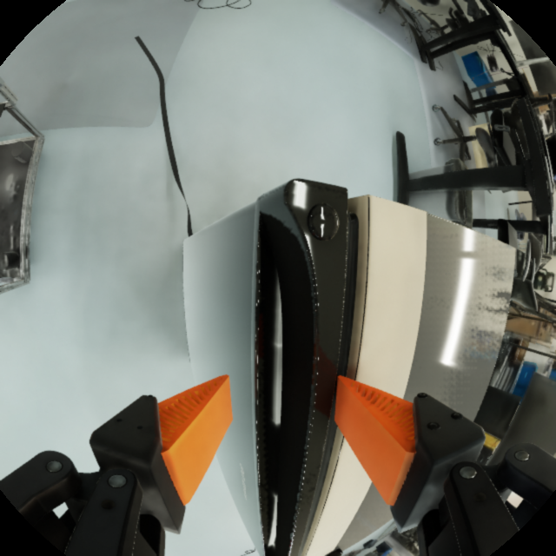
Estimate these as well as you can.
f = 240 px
In camera coordinates, the surface at (76, 428) has a depth of 67 centimeters.
The camera is separated from the surface at (353, 73) by 104 centimeters.
The depth of the surface at (356, 229) is 10 centimeters.
Looking through the camera, the surface at (265, 393) is about 12 centimeters away.
Measured from the camera, the surface at (375, 522) is 19 centimeters away.
